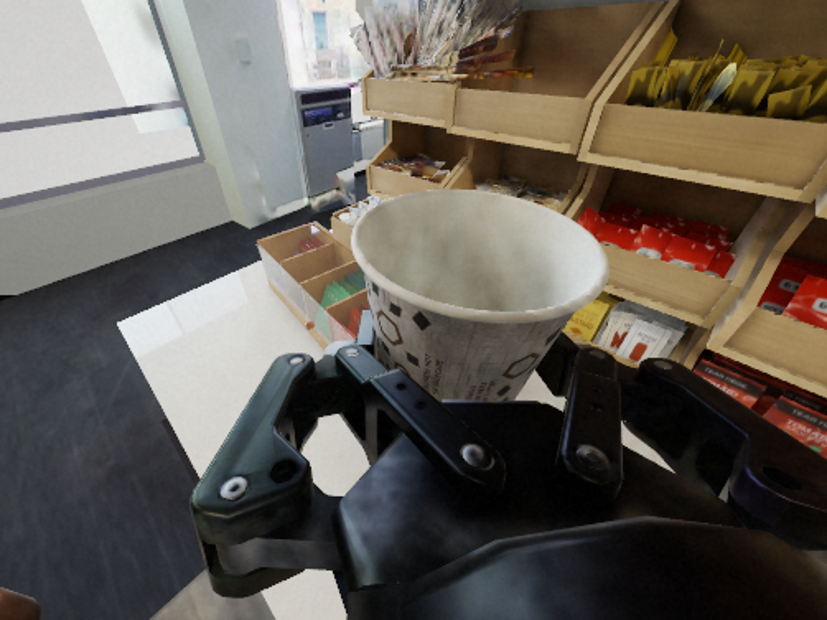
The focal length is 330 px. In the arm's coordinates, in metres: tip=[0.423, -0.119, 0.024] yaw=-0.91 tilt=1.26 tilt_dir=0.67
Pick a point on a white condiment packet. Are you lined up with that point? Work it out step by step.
White condiment packet: at (644, 345)
Where the gripper would land if it went straight down: (438, 380)
Gap right in the image ≈ 0.276 m
Gap up in the image ≈ 0.151 m
Image right, in the arm's axes = (cos(yaw), sin(yaw)) = (cos(-0.91), sin(-0.91)) = (0.614, -0.790)
Image up, in the arm's axes = (-sin(yaw), cos(yaw)) = (0.790, 0.614)
Move = gap right × image right + gap up × image up = 0.276 × (0.614, -0.790) + 0.151 × (0.790, 0.614) = (0.289, -0.125) m
Target = tip + move = (0.423, -0.119) + (0.289, -0.125) = (0.712, -0.244) m
Length of the move = √(0.289² + (-0.125)²) = 0.315 m
Lined up (within 0.02 m)? 0.315 ≥ 0.02, so no
